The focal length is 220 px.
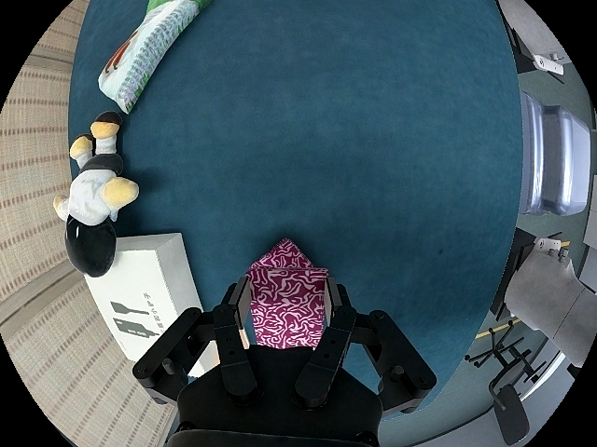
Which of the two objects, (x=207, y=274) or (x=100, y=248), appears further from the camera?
(x=207, y=274)

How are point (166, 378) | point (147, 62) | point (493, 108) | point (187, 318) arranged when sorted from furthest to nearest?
point (493, 108) > point (147, 62) > point (187, 318) > point (166, 378)

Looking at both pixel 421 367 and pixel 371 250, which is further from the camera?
pixel 371 250

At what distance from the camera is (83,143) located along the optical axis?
16.5cm

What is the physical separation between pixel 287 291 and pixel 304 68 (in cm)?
20.6

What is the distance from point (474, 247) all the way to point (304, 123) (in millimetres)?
277

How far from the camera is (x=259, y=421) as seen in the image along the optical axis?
0.055m

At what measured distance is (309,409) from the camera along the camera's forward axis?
2.35 inches

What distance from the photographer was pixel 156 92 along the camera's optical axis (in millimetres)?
180

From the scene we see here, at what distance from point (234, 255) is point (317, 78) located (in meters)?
0.208

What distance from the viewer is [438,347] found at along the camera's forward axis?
0.985 ft

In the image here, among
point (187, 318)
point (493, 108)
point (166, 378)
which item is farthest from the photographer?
point (493, 108)

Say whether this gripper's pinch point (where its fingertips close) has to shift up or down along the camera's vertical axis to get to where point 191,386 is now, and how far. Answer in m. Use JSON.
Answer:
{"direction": "down", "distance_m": 0.017}

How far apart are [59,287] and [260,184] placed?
0.434m

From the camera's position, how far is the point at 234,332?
9.3 centimetres

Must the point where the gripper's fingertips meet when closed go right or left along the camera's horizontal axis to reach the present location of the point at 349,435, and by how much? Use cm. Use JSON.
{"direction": "right", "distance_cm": 2.6}

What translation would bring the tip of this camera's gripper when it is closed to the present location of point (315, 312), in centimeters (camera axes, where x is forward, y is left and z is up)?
(0.6, -2.2, -2.1)

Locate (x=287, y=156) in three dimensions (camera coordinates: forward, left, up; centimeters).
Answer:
(20.7, 1.0, 6.5)

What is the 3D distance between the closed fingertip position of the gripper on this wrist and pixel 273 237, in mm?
83

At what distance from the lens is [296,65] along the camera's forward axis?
0.582 feet

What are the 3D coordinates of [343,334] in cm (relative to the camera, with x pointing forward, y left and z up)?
(9.3, -2.1, -5.3)

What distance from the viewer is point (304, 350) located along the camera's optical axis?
92 millimetres

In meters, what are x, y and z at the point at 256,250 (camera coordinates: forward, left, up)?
(0.237, 0.047, -0.030)

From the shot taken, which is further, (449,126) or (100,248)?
(449,126)

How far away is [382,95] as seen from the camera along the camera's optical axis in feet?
0.607

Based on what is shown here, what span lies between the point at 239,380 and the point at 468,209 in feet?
0.970

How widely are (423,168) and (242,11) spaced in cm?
26.6
